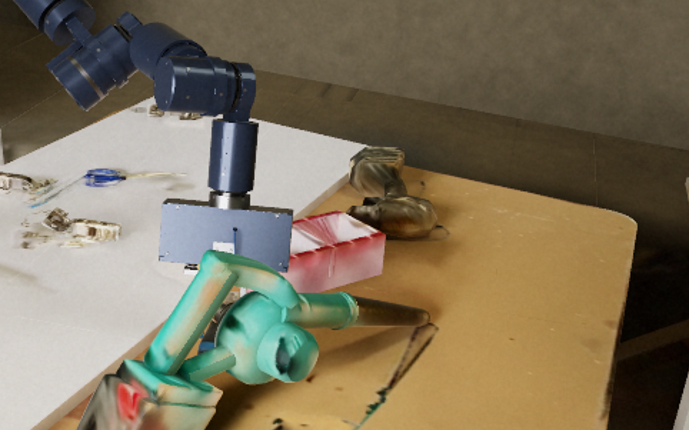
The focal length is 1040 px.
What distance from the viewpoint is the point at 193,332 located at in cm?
104.7

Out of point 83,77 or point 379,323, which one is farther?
point 83,77

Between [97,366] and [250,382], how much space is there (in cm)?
20.8

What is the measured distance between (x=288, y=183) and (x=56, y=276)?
50.5cm

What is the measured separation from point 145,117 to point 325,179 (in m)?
0.435

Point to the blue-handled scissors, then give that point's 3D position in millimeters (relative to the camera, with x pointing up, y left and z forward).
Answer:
(113, 173), at (71, 392, 1752)

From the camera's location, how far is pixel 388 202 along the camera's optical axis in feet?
5.463

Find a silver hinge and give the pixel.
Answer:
(93, 229)

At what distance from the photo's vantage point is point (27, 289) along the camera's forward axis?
137.9 centimetres

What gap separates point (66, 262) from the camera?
1460 mm

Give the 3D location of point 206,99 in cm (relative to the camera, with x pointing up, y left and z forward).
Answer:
(13.5, 16.1, 120.8)

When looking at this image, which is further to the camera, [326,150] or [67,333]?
[326,150]

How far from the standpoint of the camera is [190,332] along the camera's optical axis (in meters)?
1.046

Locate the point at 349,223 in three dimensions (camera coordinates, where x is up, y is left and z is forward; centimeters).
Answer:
(-1.3, -0.7, 156.0)

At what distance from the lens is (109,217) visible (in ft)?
5.272

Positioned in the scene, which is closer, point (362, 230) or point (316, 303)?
point (316, 303)

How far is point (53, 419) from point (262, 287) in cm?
28.6

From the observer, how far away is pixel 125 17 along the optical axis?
1.428m

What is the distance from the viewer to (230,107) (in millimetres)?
1232
